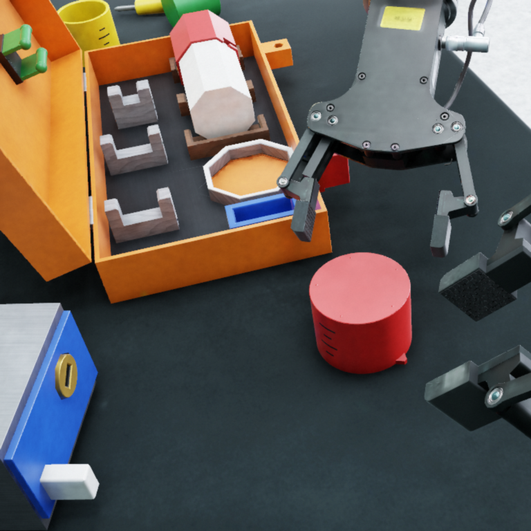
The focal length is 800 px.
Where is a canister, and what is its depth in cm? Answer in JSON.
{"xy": [222, 108], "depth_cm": 59.4}
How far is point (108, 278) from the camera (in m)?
0.492
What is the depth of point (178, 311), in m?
0.498
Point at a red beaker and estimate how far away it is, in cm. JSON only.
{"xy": [356, 286], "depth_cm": 44.4}
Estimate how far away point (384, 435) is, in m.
0.422
